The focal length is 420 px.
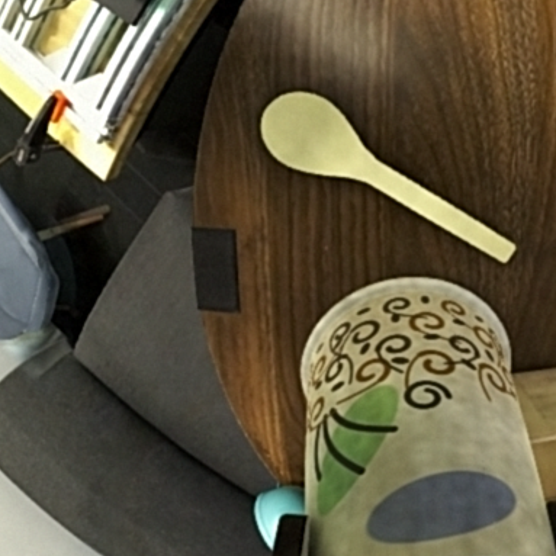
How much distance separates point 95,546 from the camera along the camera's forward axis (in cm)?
98.8

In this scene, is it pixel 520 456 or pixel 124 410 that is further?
pixel 124 410

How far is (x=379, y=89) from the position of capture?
0.187 meters

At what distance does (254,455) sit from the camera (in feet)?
3.778

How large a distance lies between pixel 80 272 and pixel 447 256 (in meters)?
1.602

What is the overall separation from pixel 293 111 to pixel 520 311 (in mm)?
166

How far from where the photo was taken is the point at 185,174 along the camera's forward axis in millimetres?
1311

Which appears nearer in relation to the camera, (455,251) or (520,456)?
(520,456)

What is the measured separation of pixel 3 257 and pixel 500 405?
1465 mm

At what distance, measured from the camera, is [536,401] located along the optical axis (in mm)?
193

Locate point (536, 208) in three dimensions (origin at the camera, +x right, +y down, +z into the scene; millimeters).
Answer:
(134, -35, 187)

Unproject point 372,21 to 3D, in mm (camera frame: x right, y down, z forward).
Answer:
(42, -126, 175)

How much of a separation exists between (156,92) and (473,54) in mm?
428

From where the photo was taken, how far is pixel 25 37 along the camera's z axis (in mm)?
446

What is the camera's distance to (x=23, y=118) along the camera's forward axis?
4.589ft

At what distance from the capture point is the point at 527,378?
0.701ft

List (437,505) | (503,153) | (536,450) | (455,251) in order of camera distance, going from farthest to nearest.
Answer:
(536,450), (455,251), (503,153), (437,505)
